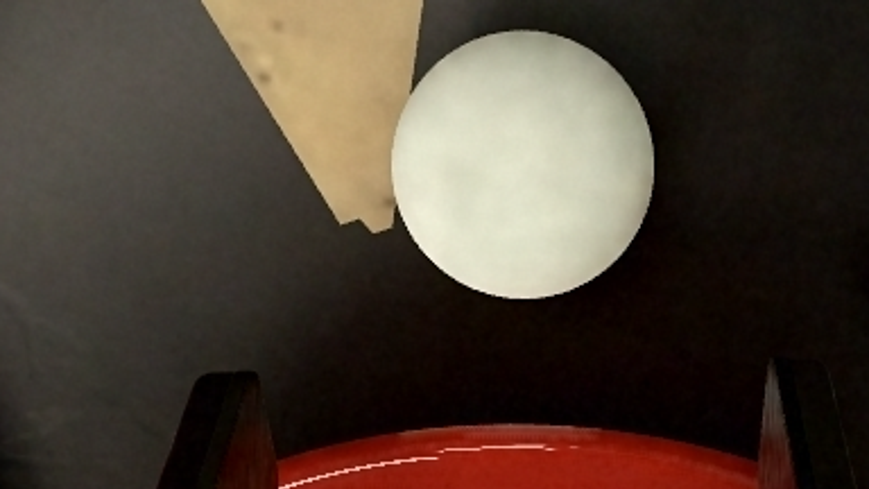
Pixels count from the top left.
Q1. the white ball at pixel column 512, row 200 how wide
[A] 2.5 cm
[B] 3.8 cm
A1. [B]

